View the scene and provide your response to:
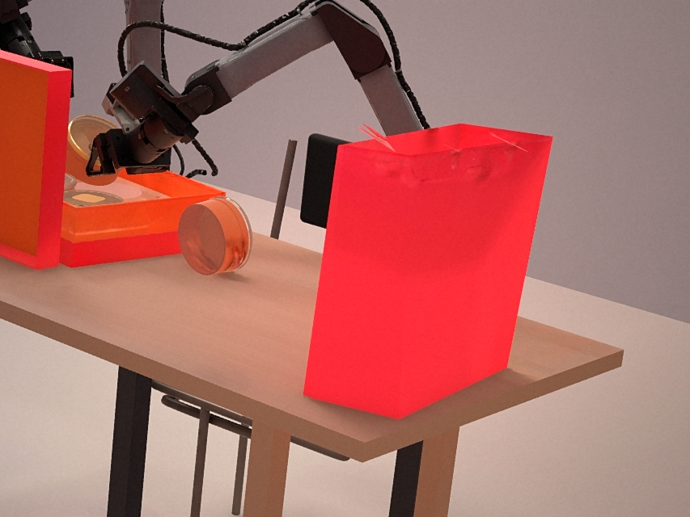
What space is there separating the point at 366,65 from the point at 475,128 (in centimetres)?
39.7

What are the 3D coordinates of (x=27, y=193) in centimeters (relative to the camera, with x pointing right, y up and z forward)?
(-46.6, 9.5, 264.6)

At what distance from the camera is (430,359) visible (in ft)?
7.245

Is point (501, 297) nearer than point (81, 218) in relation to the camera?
Yes

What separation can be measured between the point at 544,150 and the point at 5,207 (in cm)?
85.0

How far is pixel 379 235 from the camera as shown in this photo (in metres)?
2.130

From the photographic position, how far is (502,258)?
7.549ft

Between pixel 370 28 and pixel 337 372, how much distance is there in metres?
0.738

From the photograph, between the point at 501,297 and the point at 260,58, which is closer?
the point at 501,297

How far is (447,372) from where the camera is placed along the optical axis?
2.253 meters

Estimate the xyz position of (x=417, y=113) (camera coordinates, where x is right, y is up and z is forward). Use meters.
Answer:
(0.112, 0.223, 2.777)

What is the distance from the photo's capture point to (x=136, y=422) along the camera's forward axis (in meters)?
3.288

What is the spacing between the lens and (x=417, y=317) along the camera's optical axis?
2.165 meters

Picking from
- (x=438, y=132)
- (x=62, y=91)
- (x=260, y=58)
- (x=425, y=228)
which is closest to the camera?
(x=425, y=228)

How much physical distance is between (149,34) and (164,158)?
336 mm

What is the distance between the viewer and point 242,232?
8.651ft

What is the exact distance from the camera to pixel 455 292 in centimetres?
222.5
